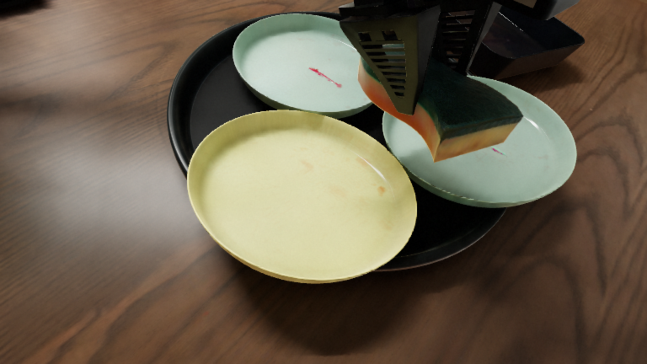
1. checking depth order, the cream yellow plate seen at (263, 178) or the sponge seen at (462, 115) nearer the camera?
The sponge.
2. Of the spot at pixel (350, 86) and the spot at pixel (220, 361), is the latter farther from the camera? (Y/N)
N.
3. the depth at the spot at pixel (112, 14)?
About 0.411 m.
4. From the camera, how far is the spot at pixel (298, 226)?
About 0.253 m.
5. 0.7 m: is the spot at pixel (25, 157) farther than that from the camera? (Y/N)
N.
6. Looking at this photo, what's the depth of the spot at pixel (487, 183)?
About 0.312 m.
